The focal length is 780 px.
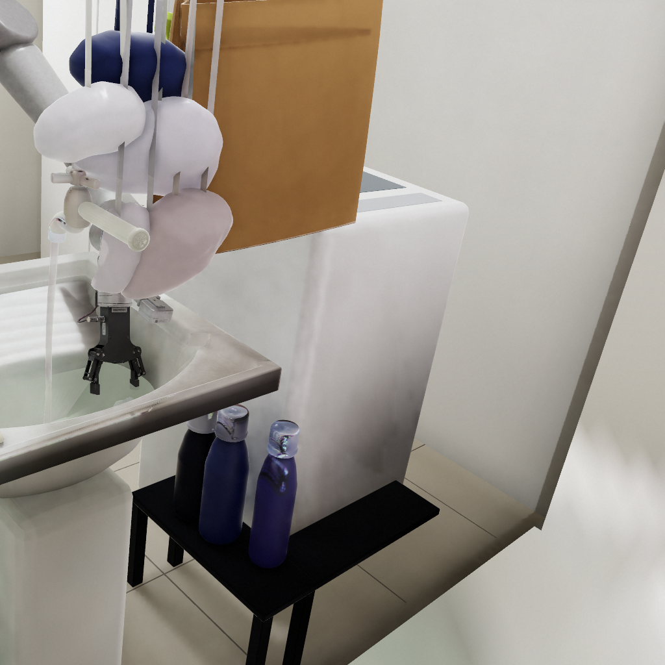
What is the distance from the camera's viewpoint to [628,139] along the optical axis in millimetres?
2068

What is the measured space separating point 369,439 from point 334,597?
42.7 cm

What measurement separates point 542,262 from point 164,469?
123.1 centimetres

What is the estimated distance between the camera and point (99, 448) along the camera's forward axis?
1.05m

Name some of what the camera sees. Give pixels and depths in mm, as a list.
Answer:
- water tap (72,214): 1030 mm
- white rounded blob (75,117): 913 mm
- purple-blue bottle (278,484): 1583 mm
- plastic bag (130,215): 1036 mm
- dark navy bottle (219,482): 1642 mm

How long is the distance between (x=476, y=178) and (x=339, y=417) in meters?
0.99

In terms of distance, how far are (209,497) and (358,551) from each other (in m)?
0.37

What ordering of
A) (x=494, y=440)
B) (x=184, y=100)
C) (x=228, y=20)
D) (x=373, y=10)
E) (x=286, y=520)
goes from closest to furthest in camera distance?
(x=184, y=100)
(x=228, y=20)
(x=373, y=10)
(x=286, y=520)
(x=494, y=440)

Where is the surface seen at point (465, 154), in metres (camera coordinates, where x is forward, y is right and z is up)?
(2.418, 0.411, 0.551)

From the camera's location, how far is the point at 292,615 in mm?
1704

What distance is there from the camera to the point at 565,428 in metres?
2.37

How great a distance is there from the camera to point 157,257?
1.08m

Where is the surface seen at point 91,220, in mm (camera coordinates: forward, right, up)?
(1008, -311, 144)

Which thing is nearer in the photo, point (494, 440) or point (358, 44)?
point (358, 44)

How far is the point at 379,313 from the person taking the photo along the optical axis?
5.770ft

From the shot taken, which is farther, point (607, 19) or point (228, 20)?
point (607, 19)

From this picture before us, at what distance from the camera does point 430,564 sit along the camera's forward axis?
2188 millimetres

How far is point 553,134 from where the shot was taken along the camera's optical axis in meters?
2.21
